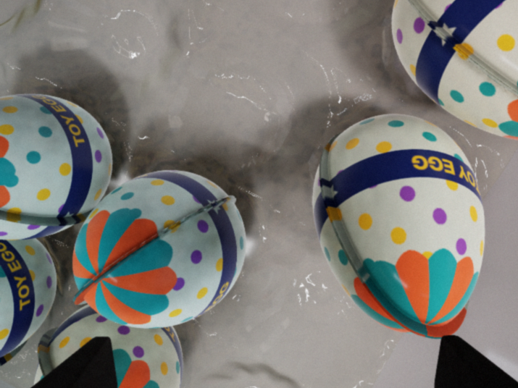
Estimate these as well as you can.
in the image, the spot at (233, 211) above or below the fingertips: Above
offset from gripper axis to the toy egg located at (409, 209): Right: 3.4 centimetres, then up: 1.0 centimetres
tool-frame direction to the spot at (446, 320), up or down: Down
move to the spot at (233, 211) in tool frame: Left: 1.4 centimetres, then down: 1.3 centimetres, then forward: 7.8 centimetres
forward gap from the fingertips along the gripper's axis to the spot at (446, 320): 2.9 centimetres
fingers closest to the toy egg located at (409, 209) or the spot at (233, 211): The toy egg located at (409, 209)
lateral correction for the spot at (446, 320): Right
